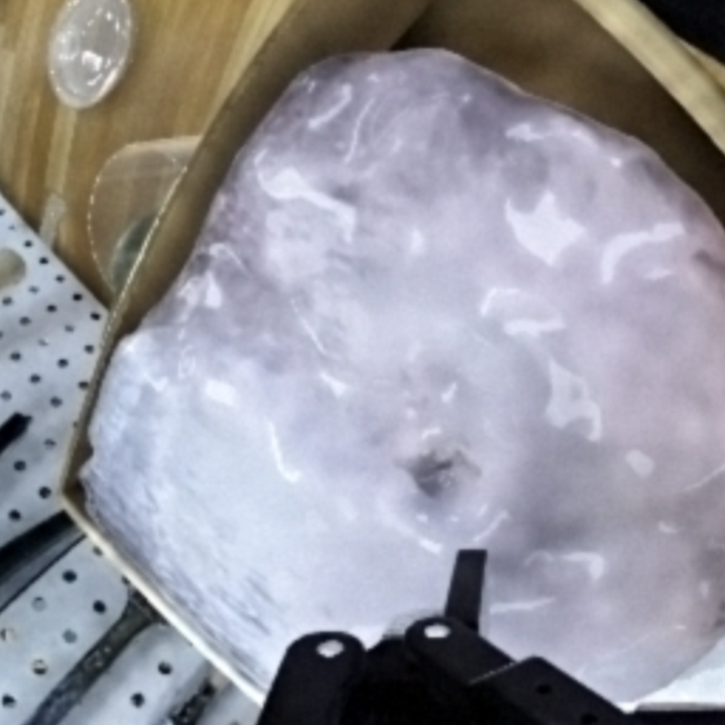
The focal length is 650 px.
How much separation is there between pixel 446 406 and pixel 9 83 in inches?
21.08

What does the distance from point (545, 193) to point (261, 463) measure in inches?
4.04

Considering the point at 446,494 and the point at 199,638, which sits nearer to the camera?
the point at 446,494

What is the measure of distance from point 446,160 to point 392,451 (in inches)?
2.89

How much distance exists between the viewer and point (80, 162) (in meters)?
0.467

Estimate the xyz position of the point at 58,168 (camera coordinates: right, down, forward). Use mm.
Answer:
(-246, -167, 482)

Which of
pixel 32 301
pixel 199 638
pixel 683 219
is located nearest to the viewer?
pixel 683 219

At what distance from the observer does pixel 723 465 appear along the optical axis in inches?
4.83

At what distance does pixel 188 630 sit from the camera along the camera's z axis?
9.11 inches

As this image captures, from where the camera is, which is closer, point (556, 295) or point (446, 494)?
point (556, 295)

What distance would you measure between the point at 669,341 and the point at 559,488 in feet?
0.144

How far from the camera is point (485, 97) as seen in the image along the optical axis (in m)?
0.129

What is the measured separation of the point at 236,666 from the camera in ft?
0.753

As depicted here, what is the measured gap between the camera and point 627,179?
12.1cm

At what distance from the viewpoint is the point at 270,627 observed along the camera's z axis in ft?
0.677

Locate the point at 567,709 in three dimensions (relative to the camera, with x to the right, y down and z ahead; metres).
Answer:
(0.026, 0.045, 0.073)

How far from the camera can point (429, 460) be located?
16.5 cm

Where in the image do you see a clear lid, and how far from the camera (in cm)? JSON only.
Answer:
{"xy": [83, 49], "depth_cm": 40.7}
